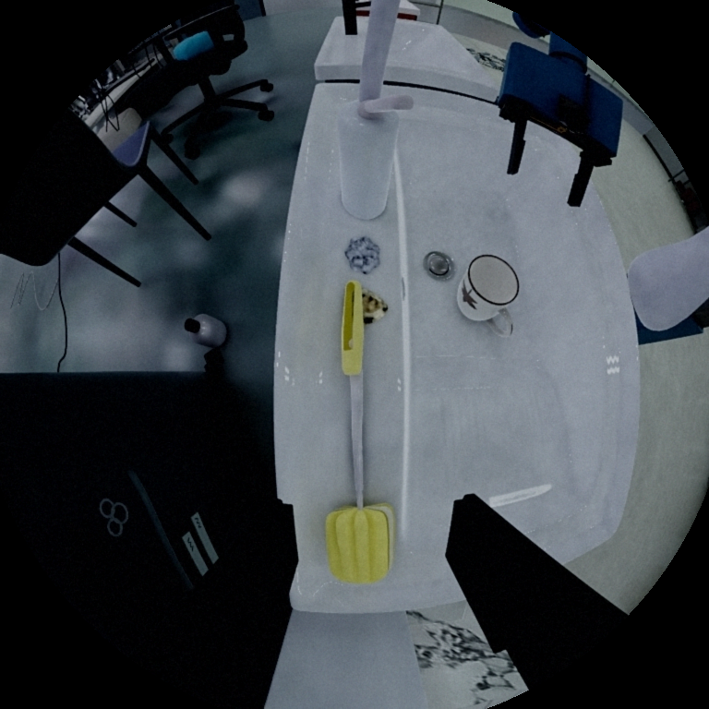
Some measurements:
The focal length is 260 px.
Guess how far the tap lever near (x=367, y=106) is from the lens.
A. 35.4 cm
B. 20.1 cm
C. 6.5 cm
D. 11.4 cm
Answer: D
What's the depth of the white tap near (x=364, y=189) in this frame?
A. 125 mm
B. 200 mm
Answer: B
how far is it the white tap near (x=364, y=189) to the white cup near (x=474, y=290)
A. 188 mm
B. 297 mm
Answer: A
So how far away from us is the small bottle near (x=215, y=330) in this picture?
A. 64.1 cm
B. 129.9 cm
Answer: A
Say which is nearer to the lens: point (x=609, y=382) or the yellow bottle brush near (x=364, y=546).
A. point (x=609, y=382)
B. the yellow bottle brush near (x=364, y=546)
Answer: B
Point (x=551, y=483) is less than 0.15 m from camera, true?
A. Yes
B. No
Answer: B
